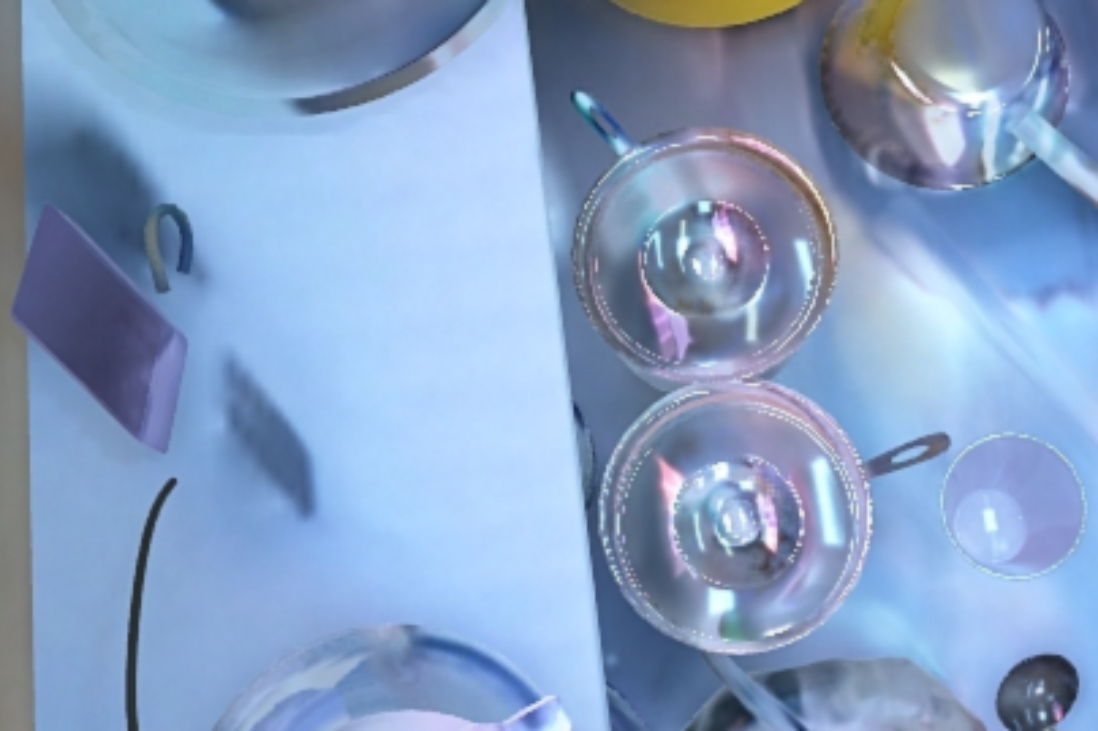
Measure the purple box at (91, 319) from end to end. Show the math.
Physical size ~ 11.5 cm
Opposite edges: (27, 255), (176, 404)
Size in pixels = sqrt((176 - 27)**2 + (404 - 255)**2) = 211 px
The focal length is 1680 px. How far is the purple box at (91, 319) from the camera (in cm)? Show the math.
Depth = focal length * physical size / size in pixels = 1680 * 11.5 / 211 = 91.6 cm
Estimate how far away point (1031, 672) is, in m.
1.152
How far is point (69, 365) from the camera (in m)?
0.907
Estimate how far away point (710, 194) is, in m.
1.127
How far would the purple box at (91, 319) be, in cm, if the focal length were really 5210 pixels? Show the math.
Depth = focal length * physical size / size in pixels = 5210 * 11.5 / 211 = 284.0 cm
